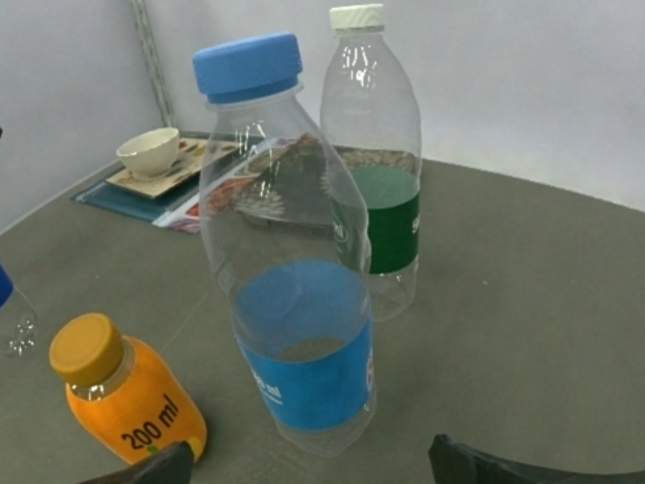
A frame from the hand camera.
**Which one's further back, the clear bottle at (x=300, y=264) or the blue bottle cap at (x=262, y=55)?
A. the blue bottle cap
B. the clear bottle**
B.

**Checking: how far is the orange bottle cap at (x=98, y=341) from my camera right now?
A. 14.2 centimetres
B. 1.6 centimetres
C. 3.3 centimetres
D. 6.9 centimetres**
A.

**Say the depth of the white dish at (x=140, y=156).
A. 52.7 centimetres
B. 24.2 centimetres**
A.

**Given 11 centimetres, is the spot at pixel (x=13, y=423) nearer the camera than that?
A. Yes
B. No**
B.

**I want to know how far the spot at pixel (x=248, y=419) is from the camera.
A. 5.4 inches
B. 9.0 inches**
B.

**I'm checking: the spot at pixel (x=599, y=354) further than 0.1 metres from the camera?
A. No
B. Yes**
B.

